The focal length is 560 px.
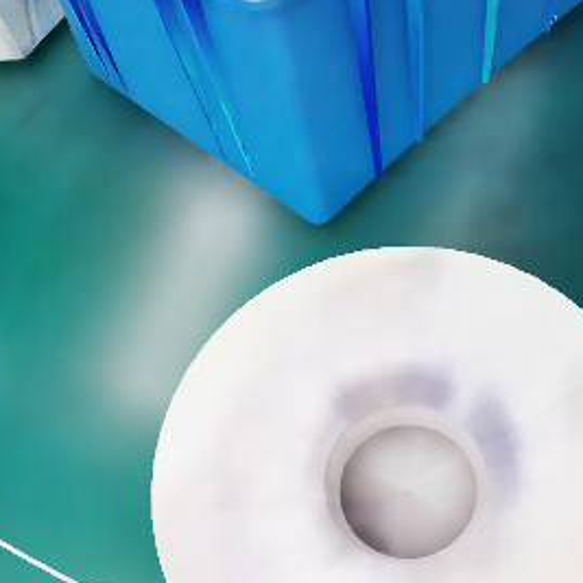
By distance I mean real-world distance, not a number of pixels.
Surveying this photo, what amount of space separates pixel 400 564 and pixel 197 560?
62 millimetres

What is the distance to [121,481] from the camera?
296 millimetres

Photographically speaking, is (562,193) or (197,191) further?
(197,191)

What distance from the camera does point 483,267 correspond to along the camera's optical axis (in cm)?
18.2

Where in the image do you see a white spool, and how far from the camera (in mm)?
[304, 507], 158 mm

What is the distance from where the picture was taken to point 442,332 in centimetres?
17.4

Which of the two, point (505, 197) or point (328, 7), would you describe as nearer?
point (328, 7)

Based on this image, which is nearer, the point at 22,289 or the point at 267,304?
the point at 267,304

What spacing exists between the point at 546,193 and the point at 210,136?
0.22 metres

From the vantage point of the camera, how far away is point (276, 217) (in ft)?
1.17

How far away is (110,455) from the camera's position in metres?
0.30

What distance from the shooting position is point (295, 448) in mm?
168

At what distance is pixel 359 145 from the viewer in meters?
0.32

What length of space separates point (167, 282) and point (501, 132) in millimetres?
245

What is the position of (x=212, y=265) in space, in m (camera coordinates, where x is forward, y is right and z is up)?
(0.350, -0.050, 0.016)

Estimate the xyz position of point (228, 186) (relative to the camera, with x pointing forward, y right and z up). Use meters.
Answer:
(0.380, -0.045, 0.071)

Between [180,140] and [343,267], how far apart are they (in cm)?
26.6

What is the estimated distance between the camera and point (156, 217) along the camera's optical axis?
15.02 inches
